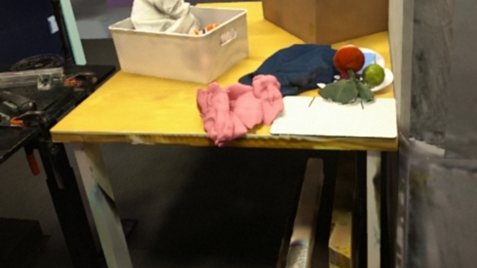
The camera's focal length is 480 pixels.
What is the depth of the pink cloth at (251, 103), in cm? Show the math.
True size ≈ 21.3 cm
Opposite edges: (202, 119), (281, 95)
Apparent size = sqrt((281 - 202)^2 + (119 - 95)^2) = 83 px
Depth = focal length * true size / apparent size = 480 * 21.3 / 83 = 123.2 cm
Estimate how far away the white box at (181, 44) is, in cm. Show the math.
True size ≈ 44.1 cm
Opposite edges: (114, 44), (248, 44)
Apparent size = 248 - 114 = 134 px
Depth = focal length * true size / apparent size = 480 * 44.1 / 134 = 158.0 cm
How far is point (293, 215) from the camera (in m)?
1.699
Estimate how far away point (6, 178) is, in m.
2.464
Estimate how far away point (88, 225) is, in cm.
168.6
